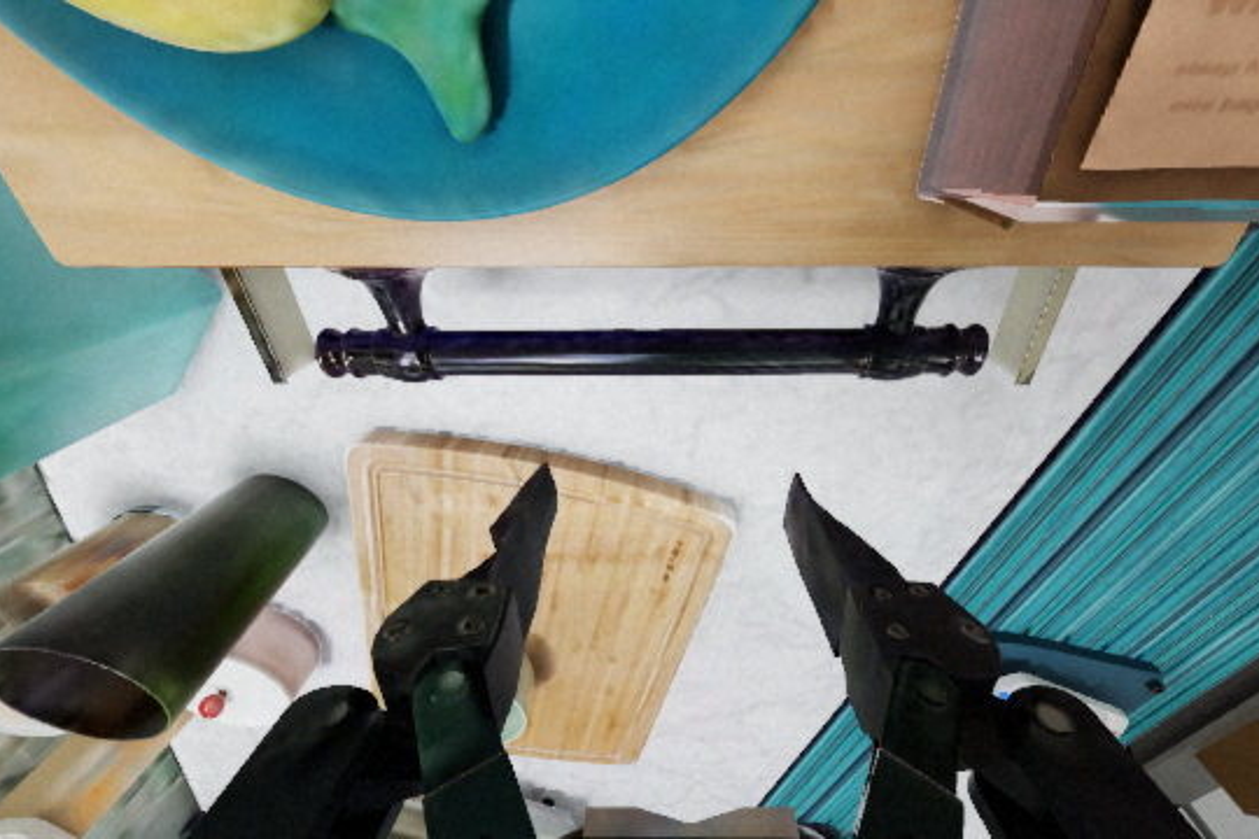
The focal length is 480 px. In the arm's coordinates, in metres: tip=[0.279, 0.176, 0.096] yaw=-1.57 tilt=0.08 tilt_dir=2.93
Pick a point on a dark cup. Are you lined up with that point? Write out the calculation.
Dark cup: pixel (164, 614)
Where the gripper would land: (672, 328)
Gap right in the image ≈ -0.290 m
Gap up in the image ≈ -0.130 m
Image right, in the arm's axes = (cos(yaw), sin(yaw)) = (cos(-1.57), sin(-1.57)) = (0.001, -1.000)
Image up, in the arm's axes = (-sin(yaw), cos(yaw)) = (1.000, 0.001)
Move = gap right * image right + gap up * image up = -0.290 * (0.001, -1.000) + (-0.130) * (1.000, 0.001) = (-0.130, 0.290) m
New position = tip + move = (0.279, 0.176) + (-0.130, 0.290) = (0.149, 0.466) m
Length of the move = sqrt((-0.130)^2 + 0.290^2) = 0.318 m
Lined up (within 0.02 m)? 0.318 >= 0.02, so no
